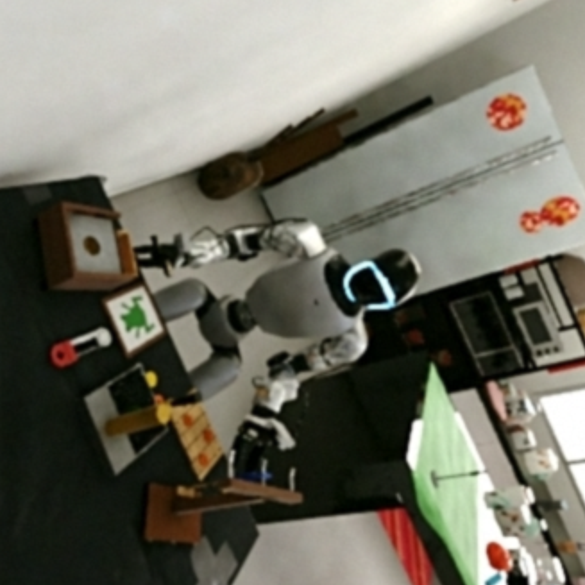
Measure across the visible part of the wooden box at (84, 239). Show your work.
Real size: about 15.7 cm
Endpoints: (84, 205), (84, 289)
Apparent size = 289 - 205 = 84 px
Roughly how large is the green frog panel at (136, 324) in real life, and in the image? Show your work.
Real size: about 12.9 cm
Endpoints: (121, 290), (146, 346)
Apparent size = sqrt((146 - 121)^2 + (346 - 290)^2) = 61 px
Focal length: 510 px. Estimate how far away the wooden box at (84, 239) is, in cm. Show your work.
Depth = focal length * real size / apparent size = 510 * 15.7 / 84 = 95.3 cm
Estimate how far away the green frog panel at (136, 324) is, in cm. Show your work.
Depth = focal length * real size / apparent size = 510 * 12.9 / 61 = 107.9 cm
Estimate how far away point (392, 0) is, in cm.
113.3
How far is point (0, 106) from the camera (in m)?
0.659
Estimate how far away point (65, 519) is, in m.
0.806
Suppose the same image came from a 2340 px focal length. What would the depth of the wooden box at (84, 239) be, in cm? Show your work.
Depth = focal length * real size / apparent size = 2340 * 15.7 / 84 = 437.4 cm
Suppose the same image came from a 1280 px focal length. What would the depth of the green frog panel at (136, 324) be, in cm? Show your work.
Depth = focal length * real size / apparent size = 1280 * 12.9 / 61 = 270.7 cm
